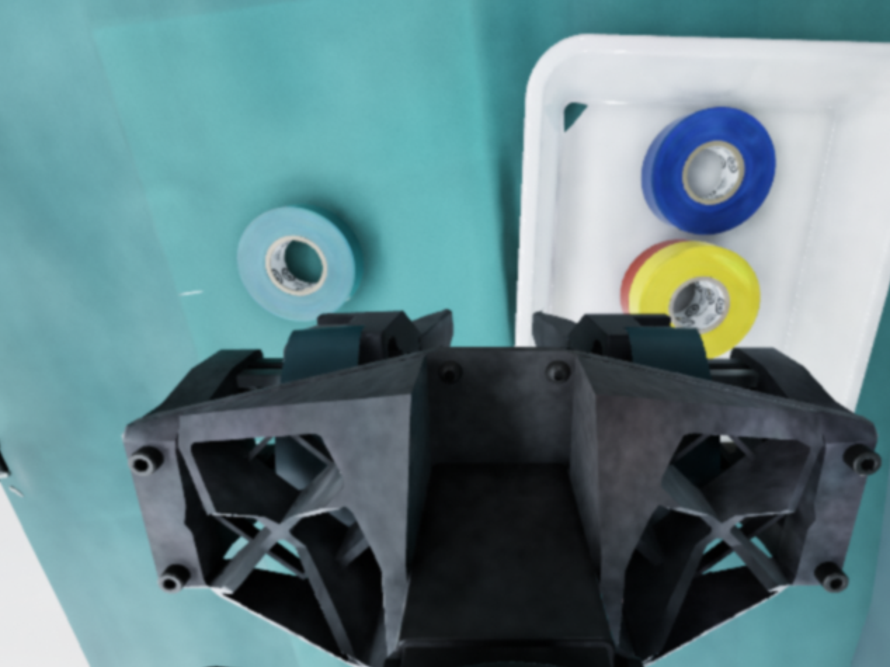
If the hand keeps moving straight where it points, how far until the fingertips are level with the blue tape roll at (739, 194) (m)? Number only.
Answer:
0.086
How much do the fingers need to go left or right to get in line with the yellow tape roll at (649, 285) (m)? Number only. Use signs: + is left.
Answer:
-0.096
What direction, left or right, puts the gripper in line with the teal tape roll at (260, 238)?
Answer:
left
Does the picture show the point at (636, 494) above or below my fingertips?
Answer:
below
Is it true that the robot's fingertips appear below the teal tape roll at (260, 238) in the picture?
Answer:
yes
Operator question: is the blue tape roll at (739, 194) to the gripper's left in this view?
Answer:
no
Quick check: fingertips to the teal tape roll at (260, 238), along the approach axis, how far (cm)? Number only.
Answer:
7.3
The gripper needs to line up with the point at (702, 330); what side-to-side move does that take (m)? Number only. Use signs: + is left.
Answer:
-0.132
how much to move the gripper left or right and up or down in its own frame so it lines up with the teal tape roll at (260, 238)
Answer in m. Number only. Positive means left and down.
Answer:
0.140, -0.029
